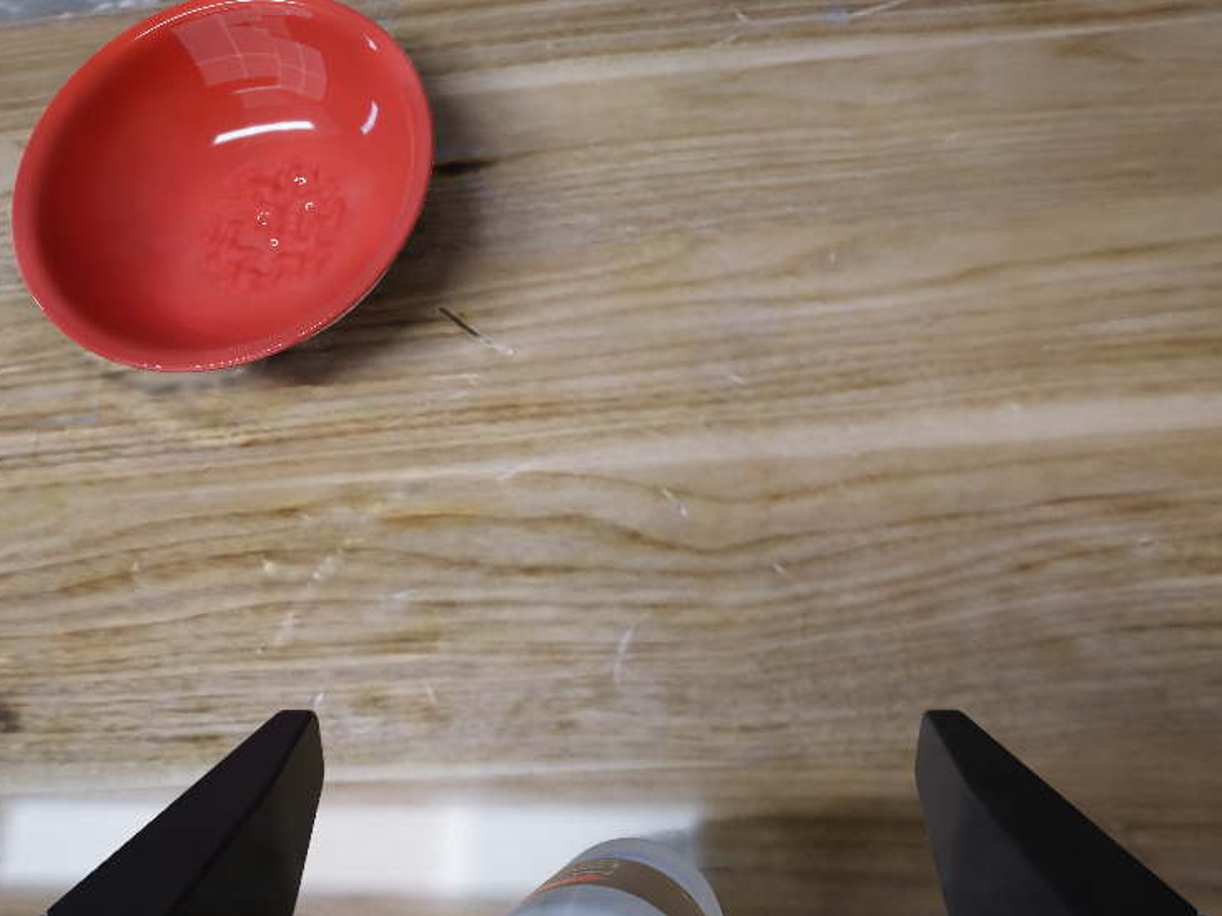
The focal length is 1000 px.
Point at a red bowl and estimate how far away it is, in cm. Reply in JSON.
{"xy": [192, 162], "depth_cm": 43.1}
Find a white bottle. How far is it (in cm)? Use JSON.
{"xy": [634, 911], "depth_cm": 21.0}
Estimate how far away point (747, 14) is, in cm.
44.3
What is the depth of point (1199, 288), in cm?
37.7
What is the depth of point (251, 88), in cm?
43.0
